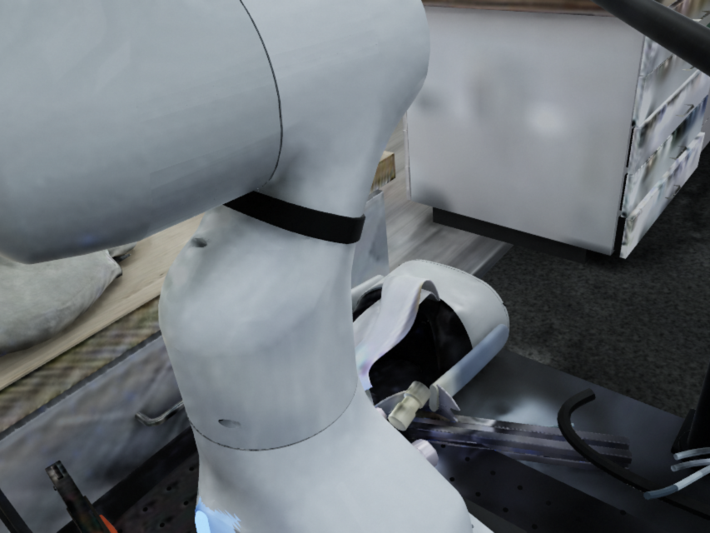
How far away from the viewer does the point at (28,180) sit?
Around 214 millimetres.

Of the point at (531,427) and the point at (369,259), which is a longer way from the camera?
The point at (369,259).

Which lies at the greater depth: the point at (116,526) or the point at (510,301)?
The point at (510,301).

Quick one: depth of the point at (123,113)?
Around 224 millimetres.

